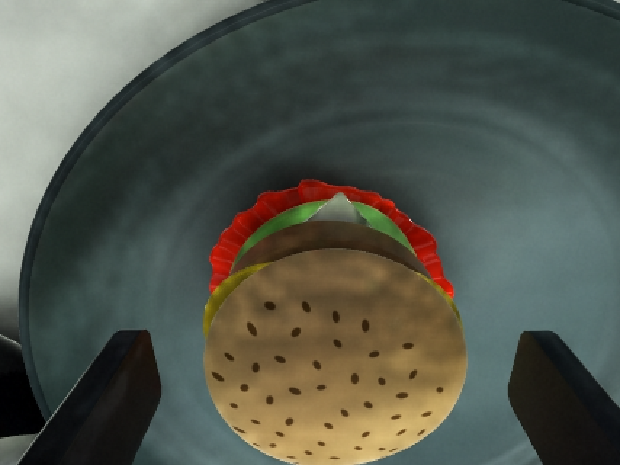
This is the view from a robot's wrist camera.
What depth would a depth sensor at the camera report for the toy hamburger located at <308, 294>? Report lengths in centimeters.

8.7

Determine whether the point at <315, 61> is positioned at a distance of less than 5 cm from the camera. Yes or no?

no

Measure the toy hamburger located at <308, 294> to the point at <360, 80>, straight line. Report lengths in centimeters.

7.1

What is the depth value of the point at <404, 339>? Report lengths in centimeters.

8.8

